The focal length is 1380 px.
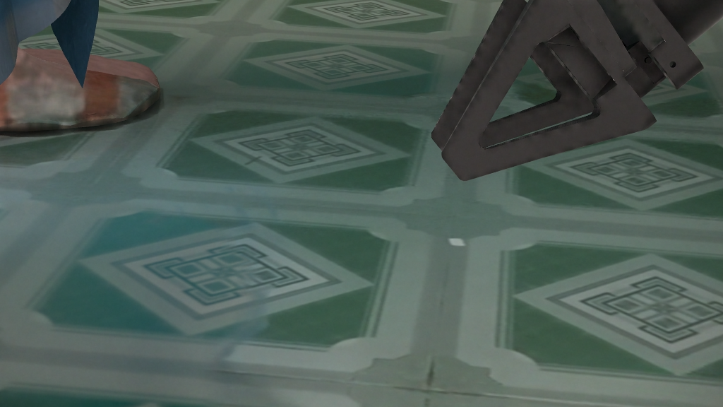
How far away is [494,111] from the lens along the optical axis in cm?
54.0

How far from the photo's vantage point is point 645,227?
1625 millimetres

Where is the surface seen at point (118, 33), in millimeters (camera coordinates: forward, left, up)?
(2448, 431, 301)

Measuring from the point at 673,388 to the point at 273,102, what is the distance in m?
0.98

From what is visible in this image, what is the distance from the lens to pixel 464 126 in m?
0.54

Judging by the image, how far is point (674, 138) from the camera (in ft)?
6.47

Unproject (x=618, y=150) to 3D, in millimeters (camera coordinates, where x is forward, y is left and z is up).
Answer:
(1908, -354, 74)

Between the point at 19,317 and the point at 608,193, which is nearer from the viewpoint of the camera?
the point at 19,317

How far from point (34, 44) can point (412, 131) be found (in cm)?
75.9

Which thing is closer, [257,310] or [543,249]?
[257,310]

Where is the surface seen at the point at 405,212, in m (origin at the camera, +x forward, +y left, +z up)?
(1.641, -0.052, -0.010)

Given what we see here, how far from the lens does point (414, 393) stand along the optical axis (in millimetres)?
1210

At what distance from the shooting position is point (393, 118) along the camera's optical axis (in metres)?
2.01

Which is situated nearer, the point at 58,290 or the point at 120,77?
the point at 58,290

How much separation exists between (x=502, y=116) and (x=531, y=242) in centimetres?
51.0

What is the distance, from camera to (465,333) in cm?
133.0

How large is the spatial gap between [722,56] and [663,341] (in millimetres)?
1253

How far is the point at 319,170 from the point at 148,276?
401 millimetres

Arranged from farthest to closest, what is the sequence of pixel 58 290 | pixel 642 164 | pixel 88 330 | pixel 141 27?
1. pixel 141 27
2. pixel 642 164
3. pixel 58 290
4. pixel 88 330

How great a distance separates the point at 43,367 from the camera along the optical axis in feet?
4.03

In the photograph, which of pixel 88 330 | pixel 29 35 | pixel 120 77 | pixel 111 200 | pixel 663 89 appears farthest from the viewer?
pixel 663 89

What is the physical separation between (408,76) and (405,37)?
0.913ft

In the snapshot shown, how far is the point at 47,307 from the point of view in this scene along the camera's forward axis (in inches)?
53.06
